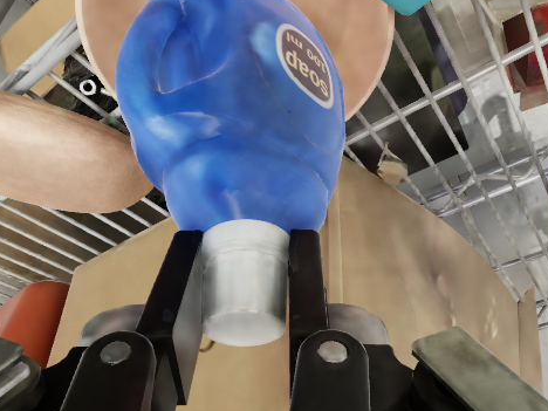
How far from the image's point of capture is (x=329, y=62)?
0.164 metres

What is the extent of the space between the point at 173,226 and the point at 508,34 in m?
0.543

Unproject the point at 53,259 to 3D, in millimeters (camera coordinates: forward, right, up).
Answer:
(658, -306, -75)

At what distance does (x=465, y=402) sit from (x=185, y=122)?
8.5 centimetres

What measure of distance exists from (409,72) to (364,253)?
47.5 cm

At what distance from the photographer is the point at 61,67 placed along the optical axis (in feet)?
2.140

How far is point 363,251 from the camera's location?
27.1 cm

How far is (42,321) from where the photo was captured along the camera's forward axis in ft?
1.231

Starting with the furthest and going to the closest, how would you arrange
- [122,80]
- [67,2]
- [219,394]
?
[67,2]
[219,394]
[122,80]

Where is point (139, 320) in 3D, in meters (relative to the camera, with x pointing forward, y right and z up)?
(0.089, -0.025, -0.022)

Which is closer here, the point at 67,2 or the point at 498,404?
the point at 498,404

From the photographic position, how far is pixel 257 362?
0.772 feet

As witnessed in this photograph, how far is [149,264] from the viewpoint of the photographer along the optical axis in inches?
12.91

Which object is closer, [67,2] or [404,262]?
[404,262]

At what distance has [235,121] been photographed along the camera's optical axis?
11.5 cm

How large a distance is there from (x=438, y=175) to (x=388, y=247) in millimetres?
70

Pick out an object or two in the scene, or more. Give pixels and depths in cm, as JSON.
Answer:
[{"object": "blue bottle", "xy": [255, 136], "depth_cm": 11.6}]

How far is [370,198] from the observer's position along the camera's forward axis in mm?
300
